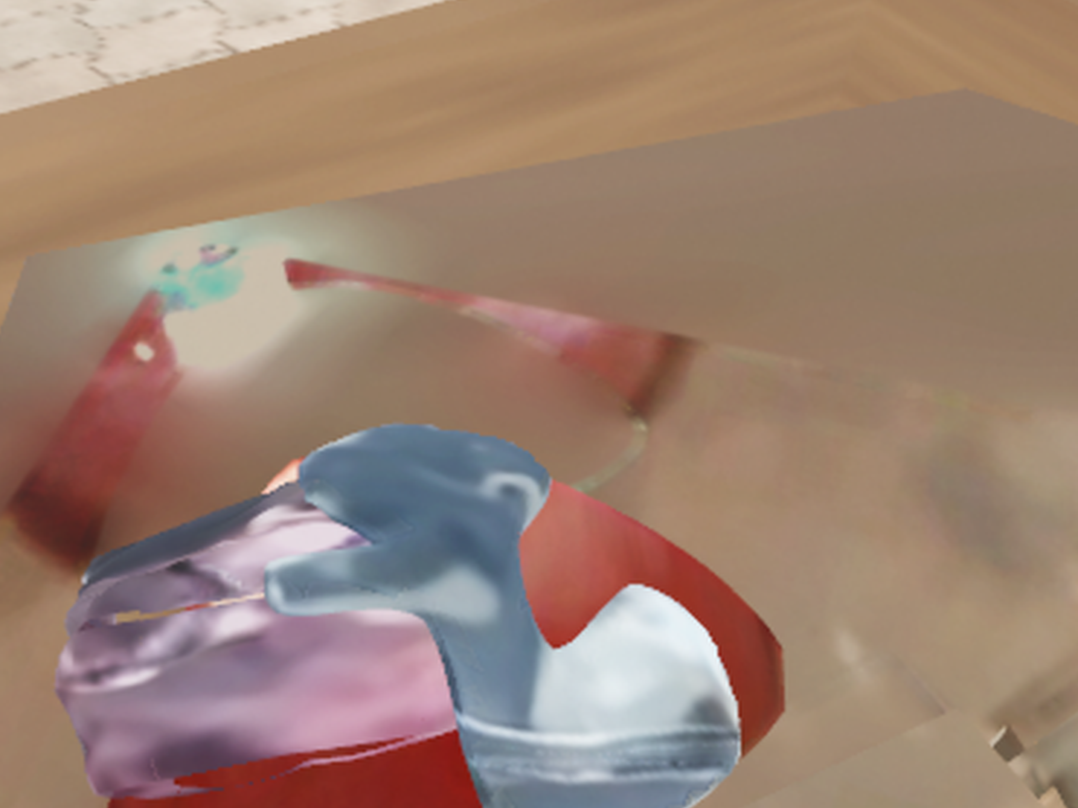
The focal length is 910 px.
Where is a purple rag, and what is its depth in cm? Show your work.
Pixel: (193, 664)
Opposite edges: (63, 708), (356, 610)
Span in the image = √((356 - 63)² + (708 - 610)²) = 309 px
Physical span ≈ 7.1 cm
Distance from the camera = focal length · physical span / span in the image = 910 · 7.1 / 309 = 20.9 cm
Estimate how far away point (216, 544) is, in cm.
25.0
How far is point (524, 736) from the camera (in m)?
0.212
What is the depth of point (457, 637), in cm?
22.3
